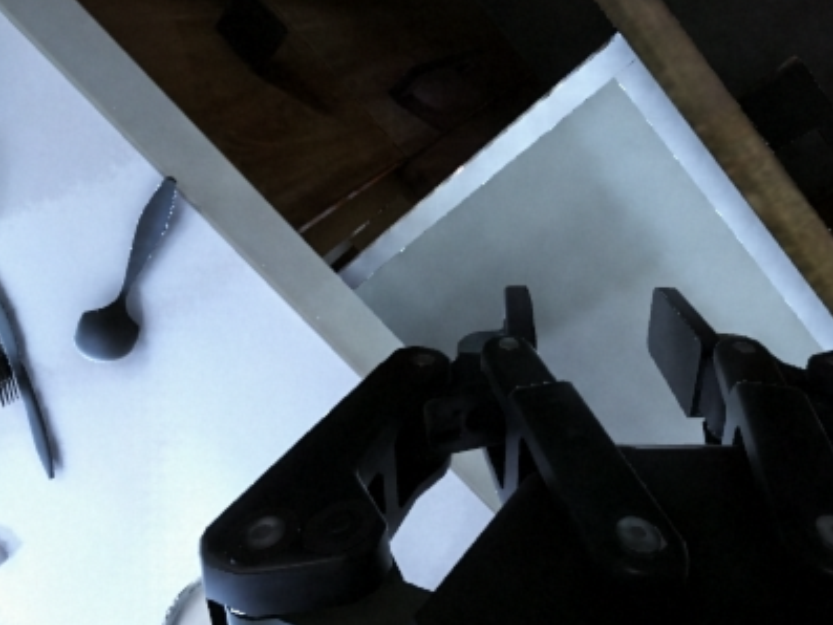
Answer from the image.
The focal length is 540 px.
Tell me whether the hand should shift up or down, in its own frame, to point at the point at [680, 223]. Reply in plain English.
In the gripper's frame, pointing straight at the point at [680, 223] requires the gripper to move down.
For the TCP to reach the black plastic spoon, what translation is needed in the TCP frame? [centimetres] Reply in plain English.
Approximately 22.1 cm to the left, 5.9 cm down and 9.9 cm forward.
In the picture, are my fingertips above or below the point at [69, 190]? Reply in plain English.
In the picture, the fingertips are below the point at [69, 190].
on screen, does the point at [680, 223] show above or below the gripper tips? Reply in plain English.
In the camera image, the point at [680, 223] is above the gripper tips.
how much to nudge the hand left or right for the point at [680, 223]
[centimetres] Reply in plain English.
Close to 9.3 cm to the right.
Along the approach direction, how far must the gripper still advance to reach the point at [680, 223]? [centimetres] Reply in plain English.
I'd say 17.8 cm.
